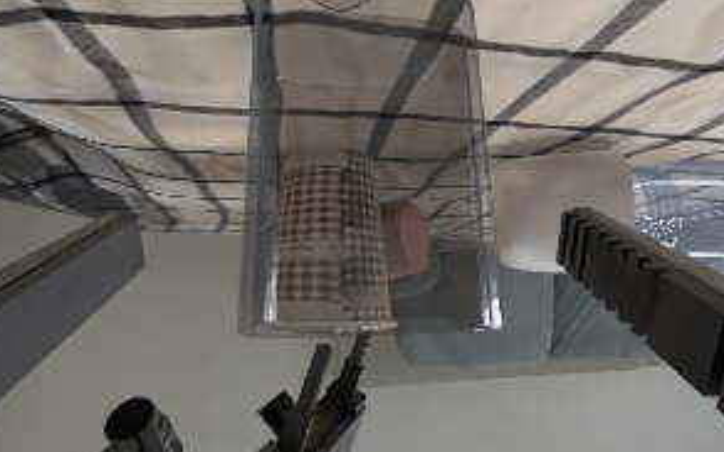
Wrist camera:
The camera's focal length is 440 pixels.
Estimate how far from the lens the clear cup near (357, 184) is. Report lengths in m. About 0.094 m
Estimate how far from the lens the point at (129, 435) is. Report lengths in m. About 0.579 m
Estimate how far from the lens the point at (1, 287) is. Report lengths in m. About 0.063 m
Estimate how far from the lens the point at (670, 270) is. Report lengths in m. About 0.065 m
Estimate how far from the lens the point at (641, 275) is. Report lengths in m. About 0.068 m
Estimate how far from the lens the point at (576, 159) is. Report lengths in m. About 0.224 m
